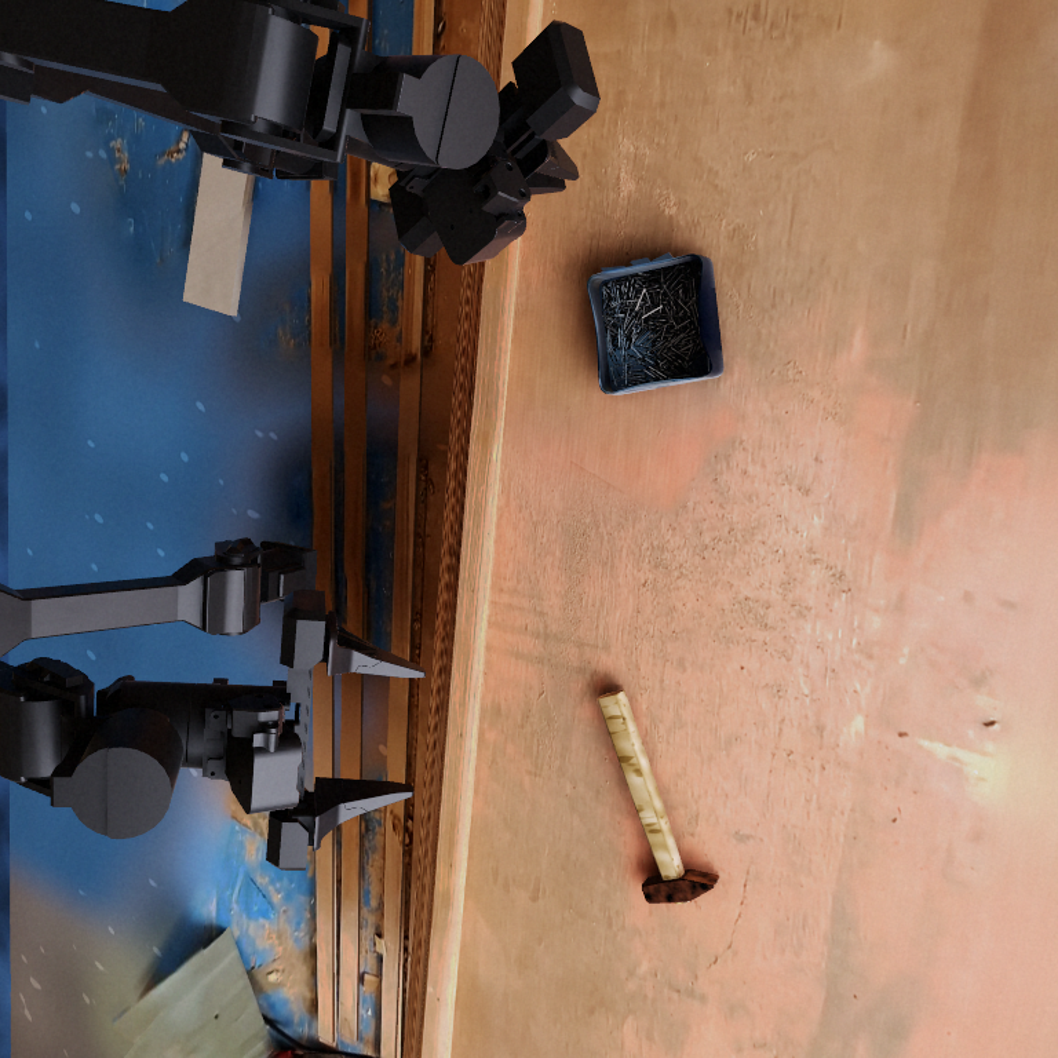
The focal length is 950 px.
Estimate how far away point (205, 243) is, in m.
1.498
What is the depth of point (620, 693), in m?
0.893
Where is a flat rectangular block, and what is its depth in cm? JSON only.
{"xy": [223, 214], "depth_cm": 147.1}
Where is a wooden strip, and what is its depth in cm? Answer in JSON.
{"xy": [361, 258], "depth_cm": 134.9}
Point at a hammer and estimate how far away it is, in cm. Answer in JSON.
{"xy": [659, 890], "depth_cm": 88.9}
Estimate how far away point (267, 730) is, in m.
0.574
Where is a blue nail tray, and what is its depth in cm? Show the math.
Location: (711, 321)
Endpoints: (647, 257), (663, 387)
Size in the image = √((663 - 647)² + (387 - 257)²) = 131 px
Actual size ≈ 11.1 cm
Depth = focal length × actual size / size in the image = 950 × 11.1 / 131 = 80.5 cm
